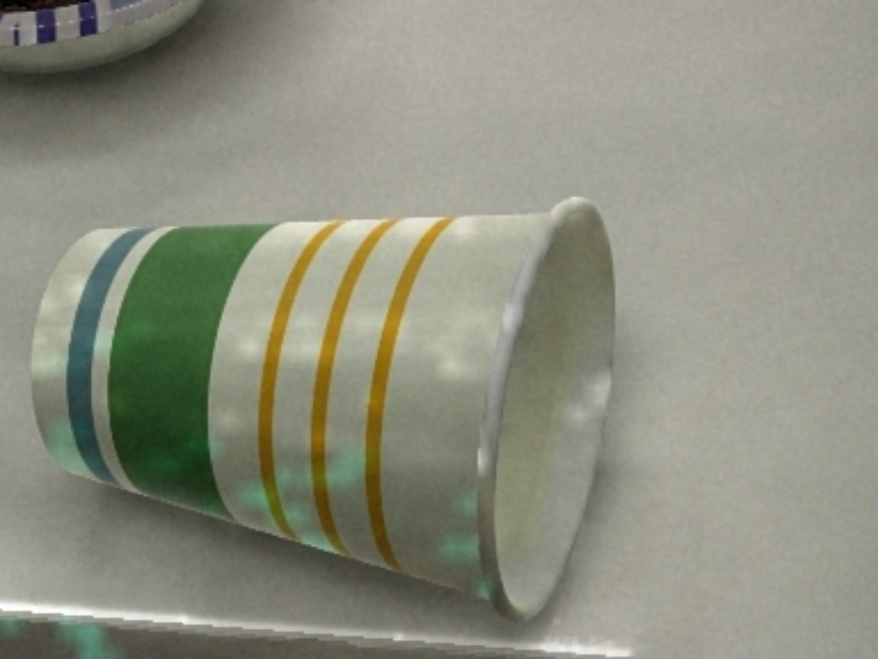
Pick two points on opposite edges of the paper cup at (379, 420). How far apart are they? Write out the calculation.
Physical span ≈ 13.1 cm
Opposite edges: (43, 443), (608, 405)
Span in pixels = √((608 − 43)² + (443 − 405)²) = 566 px
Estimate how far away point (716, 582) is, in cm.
36.6
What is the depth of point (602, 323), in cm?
37.1
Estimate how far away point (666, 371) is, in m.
0.40
